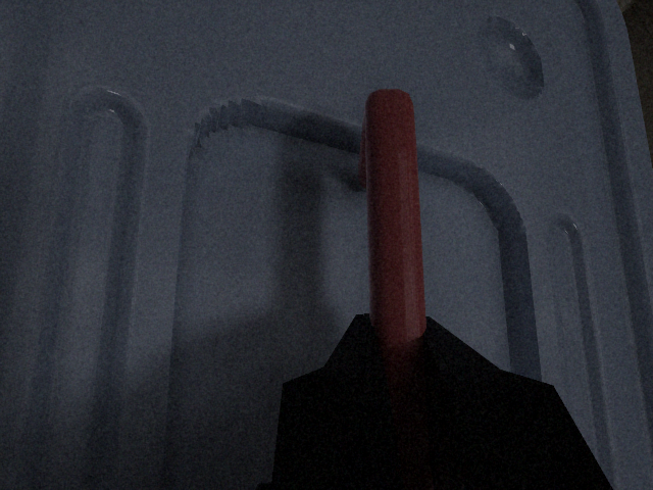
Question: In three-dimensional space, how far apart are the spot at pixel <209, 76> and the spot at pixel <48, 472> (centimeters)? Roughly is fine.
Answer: It comes to 8 cm.

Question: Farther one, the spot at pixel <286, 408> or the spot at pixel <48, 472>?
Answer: The spot at pixel <48, 472> is deeper.

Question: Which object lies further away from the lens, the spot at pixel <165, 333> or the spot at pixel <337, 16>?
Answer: My answer is the spot at pixel <337, 16>.

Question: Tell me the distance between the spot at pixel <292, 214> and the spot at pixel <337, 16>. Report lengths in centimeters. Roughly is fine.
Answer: 5 cm

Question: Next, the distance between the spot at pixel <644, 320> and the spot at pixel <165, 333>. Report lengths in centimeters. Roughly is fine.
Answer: Close to 12 cm.

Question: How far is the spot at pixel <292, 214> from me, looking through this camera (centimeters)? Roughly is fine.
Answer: About 14 cm.

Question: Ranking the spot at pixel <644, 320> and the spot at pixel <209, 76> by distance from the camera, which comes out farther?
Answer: The spot at pixel <644, 320>, it's more distant.

